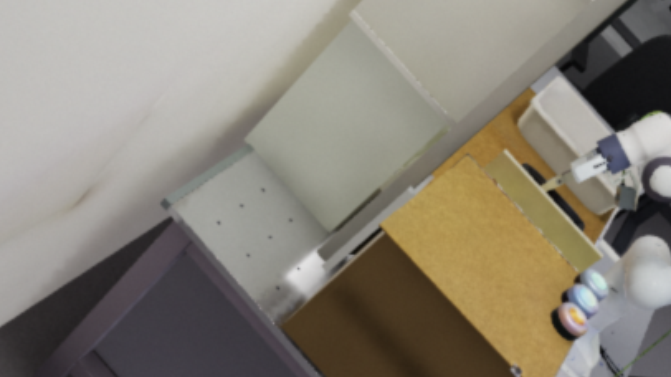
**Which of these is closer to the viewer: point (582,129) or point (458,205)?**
The closer one is point (458,205).

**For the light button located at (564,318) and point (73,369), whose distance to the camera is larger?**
That's point (73,369).

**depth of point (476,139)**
I'd estimate 266 cm.

